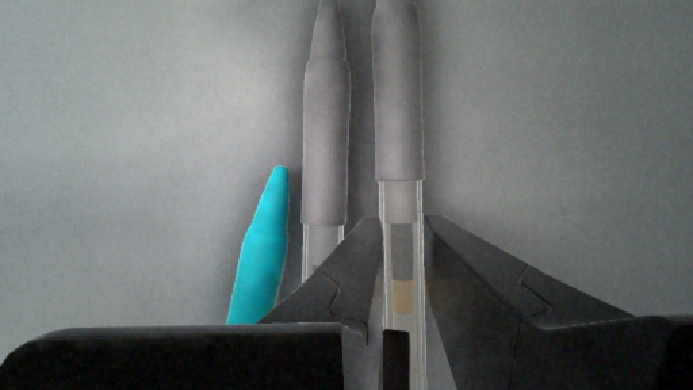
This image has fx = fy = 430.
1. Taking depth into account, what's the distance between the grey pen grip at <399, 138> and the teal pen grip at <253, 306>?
Around 2.1 inches.
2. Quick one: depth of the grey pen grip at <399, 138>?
That's 3.9 inches.
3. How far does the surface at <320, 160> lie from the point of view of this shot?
The camera is 4.1 inches from the surface at <320, 160>.
